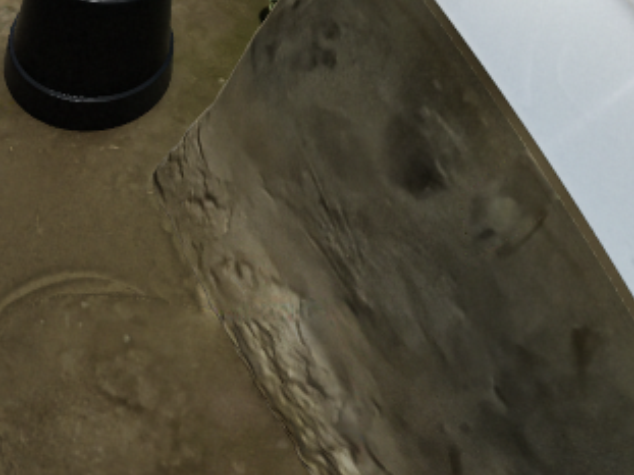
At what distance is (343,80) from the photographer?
13.08 inches

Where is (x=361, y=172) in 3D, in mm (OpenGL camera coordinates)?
(29, 42, -339)

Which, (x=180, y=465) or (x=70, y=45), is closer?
(x=180, y=465)

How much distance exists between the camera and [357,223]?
13.94 inches

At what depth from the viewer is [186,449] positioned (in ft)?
1.498

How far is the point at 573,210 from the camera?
0.237 meters

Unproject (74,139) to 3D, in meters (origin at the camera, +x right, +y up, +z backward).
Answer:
(-0.277, 0.105, -0.551)

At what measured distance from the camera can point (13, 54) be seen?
51.3 centimetres

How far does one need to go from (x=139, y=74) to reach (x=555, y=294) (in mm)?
487

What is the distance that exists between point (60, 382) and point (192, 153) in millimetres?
245

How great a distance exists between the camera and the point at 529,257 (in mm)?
261

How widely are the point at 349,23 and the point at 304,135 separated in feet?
0.291

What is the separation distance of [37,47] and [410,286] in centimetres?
44.9

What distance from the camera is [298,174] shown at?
1.281 ft

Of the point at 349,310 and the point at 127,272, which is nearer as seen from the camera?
the point at 349,310

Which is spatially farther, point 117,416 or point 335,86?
point 117,416

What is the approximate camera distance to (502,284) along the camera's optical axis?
0.277 meters

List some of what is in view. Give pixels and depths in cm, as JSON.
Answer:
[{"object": "white topped block", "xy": [384, 217], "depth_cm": 33.4}, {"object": "black plastic pot", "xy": [90, 43], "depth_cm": 48.0}]
